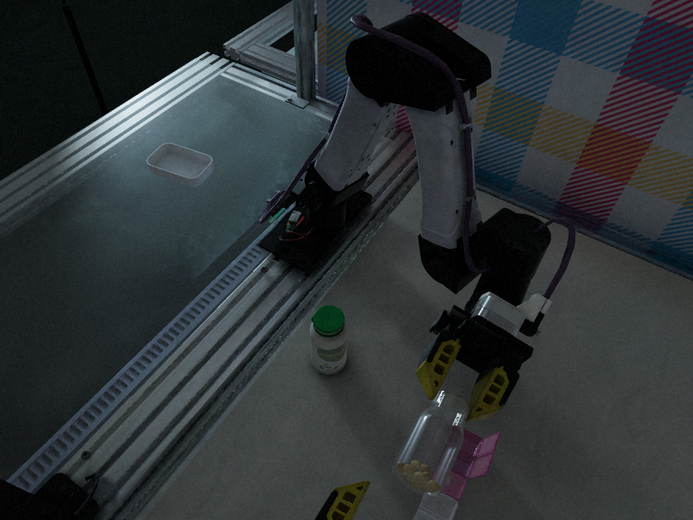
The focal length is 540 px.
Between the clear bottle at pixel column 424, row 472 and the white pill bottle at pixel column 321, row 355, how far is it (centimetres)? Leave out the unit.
25.1
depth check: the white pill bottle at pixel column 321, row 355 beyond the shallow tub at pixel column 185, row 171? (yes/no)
No.
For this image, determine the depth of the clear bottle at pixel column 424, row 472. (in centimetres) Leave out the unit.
49.0
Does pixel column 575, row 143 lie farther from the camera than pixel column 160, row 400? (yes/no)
Yes.
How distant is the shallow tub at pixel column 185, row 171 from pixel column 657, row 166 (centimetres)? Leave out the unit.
80.6
